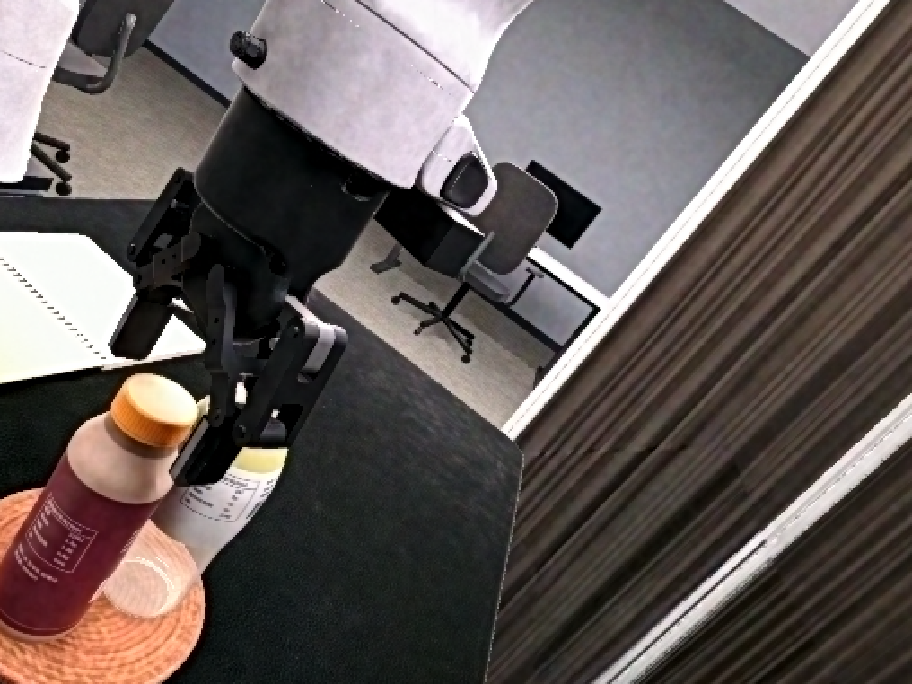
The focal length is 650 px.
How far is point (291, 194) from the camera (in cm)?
25.0
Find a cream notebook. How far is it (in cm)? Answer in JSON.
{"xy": [42, 304], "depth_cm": 61.9}
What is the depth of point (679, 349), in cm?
118.8
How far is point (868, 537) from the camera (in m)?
0.888
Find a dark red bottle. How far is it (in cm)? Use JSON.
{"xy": [78, 494], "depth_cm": 31.5}
